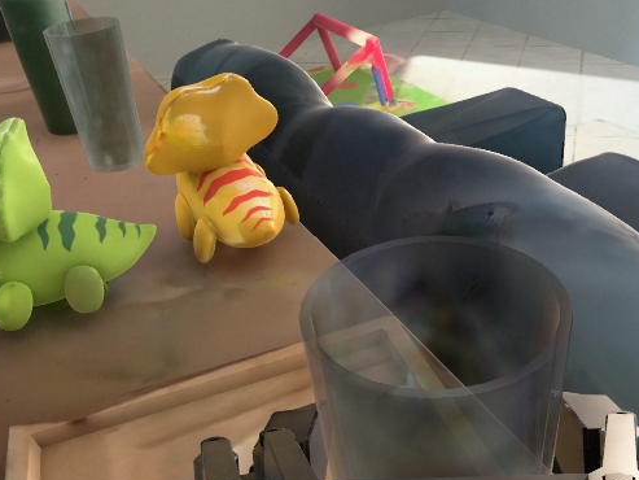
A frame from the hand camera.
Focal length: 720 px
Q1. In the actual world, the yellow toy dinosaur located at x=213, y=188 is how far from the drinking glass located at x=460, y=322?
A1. 349mm

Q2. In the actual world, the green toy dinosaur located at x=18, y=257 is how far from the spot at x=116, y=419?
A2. 152mm

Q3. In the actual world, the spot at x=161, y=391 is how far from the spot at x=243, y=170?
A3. 199mm

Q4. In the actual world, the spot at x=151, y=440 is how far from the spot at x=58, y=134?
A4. 549mm

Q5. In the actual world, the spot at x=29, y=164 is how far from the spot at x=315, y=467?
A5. 375mm

